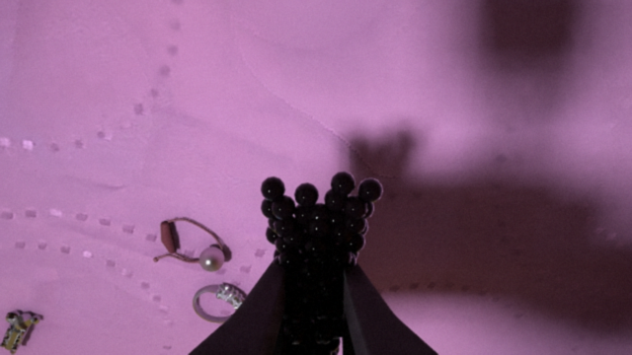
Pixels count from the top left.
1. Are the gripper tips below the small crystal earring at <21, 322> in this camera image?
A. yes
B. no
B
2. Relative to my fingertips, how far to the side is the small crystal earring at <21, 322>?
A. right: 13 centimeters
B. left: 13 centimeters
B
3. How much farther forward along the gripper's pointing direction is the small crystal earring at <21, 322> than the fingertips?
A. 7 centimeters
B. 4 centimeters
B
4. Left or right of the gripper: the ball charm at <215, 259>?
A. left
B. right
A
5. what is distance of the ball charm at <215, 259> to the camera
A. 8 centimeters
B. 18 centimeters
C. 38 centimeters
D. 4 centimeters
B
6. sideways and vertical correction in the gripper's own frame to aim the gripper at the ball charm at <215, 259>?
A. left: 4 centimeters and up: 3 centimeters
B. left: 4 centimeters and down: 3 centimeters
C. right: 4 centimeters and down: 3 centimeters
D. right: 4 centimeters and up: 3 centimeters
B
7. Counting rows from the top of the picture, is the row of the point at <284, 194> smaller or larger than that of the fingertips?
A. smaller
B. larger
A
